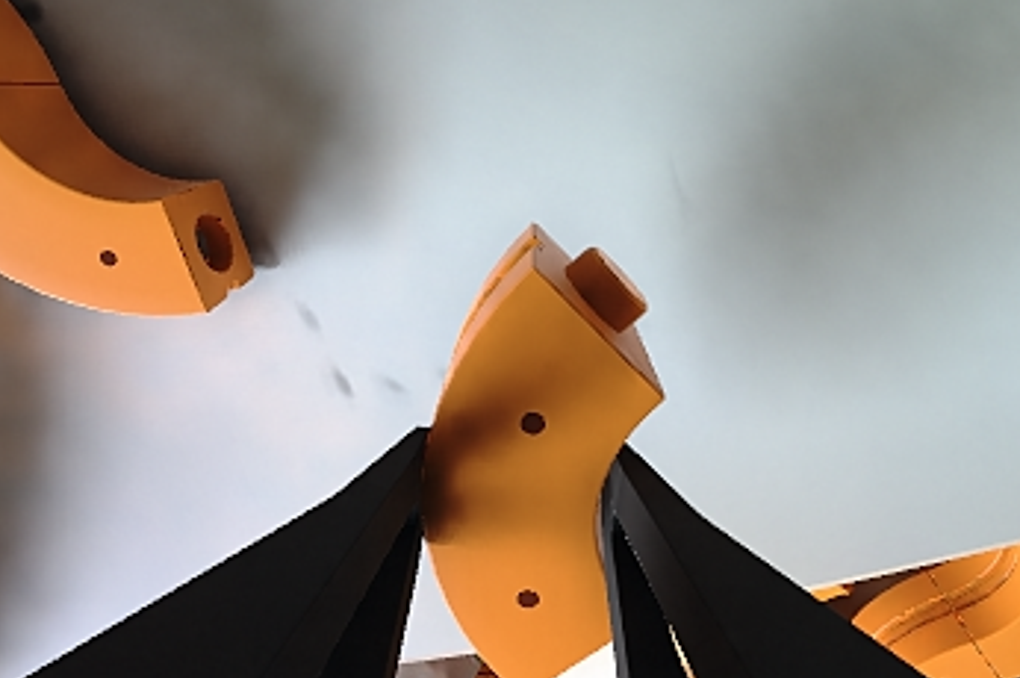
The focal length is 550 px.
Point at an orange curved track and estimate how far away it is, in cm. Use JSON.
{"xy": [546, 417], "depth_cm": 9.6}
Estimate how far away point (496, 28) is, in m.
0.170
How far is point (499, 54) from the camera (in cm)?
16.9
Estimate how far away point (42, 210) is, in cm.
14.5
